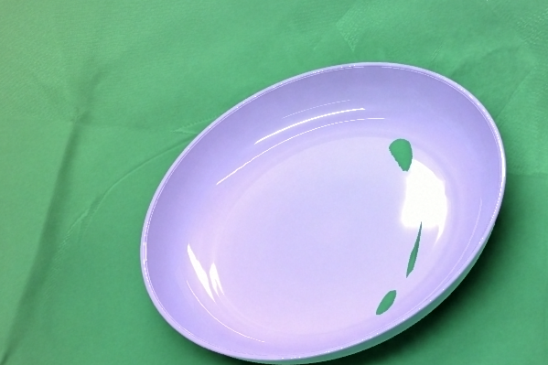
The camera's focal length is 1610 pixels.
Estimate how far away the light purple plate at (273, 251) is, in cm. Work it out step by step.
Physical size ≈ 19.9 cm
Opposite edges: (152, 301), (497, 128)
Apparent size = √((497 - 152)² + (301 - 128)²) = 386 px
Depth = focal length × physical size / apparent size = 1610 × 19.9 / 386 = 83.0 cm
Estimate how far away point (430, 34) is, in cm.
92.7
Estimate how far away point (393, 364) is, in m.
0.781
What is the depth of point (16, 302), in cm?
89.2
